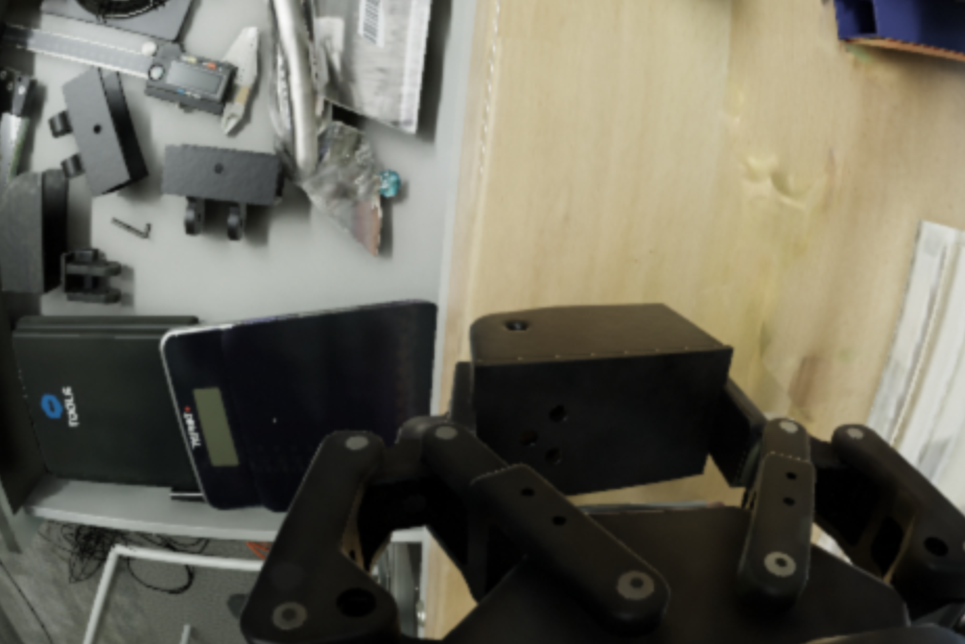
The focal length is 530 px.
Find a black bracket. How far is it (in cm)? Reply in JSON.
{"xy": [636, 392], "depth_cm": 13.7}
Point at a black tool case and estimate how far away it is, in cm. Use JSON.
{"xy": [126, 440], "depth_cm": 32.5}
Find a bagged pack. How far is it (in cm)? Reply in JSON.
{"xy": [370, 47], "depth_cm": 29.0}
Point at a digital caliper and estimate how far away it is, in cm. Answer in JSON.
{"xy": [226, 90], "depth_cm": 29.2}
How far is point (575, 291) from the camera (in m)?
0.236
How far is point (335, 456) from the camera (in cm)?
10.4
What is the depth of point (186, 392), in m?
0.323
